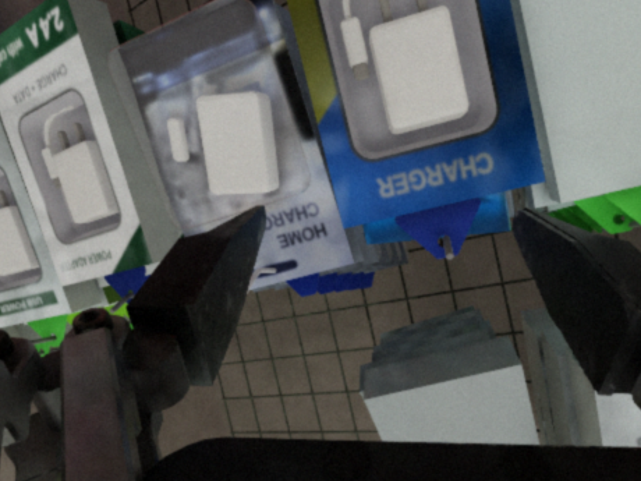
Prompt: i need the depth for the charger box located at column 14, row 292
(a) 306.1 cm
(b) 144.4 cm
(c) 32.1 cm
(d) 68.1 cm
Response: c

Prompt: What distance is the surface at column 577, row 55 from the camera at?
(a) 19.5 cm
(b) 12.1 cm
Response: a

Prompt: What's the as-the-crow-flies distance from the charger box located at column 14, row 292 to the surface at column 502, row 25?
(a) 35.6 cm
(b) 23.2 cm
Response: a

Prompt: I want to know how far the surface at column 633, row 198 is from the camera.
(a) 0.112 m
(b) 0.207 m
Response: b

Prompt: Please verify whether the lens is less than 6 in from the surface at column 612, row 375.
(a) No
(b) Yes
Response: b

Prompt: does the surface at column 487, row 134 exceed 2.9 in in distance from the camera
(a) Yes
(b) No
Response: a

